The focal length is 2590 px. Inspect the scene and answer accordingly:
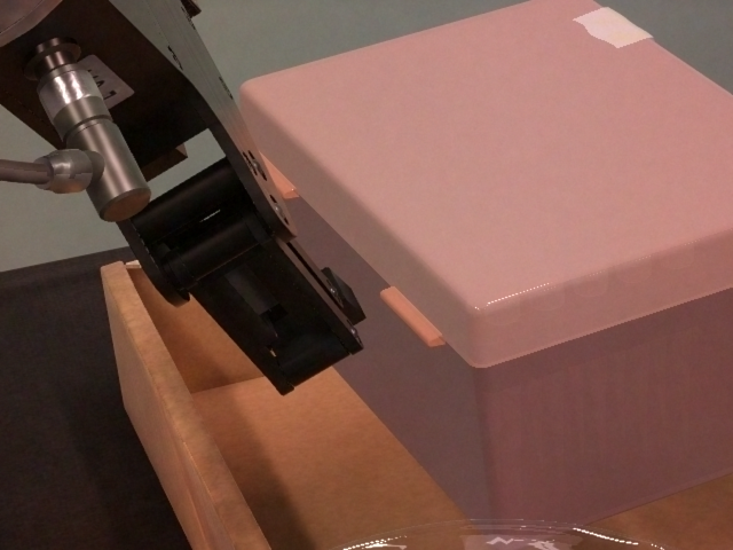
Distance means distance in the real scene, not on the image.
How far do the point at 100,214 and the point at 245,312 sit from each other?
0.245 feet

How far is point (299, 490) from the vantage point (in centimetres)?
61.7

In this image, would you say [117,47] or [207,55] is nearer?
[117,47]

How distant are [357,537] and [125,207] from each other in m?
0.22

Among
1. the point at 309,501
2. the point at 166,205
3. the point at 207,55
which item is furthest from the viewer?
the point at 309,501

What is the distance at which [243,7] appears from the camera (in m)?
1.01

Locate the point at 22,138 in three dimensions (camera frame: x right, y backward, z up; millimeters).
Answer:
(-135, -1015, 54)

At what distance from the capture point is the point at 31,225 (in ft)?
3.39

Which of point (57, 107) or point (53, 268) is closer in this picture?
point (57, 107)

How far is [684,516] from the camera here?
1.948 feet

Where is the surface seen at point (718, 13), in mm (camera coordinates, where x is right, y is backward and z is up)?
(146, -1074, 109)

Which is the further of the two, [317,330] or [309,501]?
[309,501]

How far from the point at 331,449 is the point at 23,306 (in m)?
0.12

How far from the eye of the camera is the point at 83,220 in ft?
3.41

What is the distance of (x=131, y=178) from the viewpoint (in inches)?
15.47

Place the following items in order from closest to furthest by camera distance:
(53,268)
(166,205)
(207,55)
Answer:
(166,205) < (207,55) < (53,268)

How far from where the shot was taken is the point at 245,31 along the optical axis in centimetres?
102.0

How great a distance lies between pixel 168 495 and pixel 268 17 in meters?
0.43

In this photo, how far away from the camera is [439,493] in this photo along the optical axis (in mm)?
611

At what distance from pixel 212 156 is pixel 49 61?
2.104ft

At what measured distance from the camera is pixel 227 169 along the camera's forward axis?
44.6cm

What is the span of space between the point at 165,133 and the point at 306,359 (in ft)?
0.20

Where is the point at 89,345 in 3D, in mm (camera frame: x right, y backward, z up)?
(-73, -687, -19)
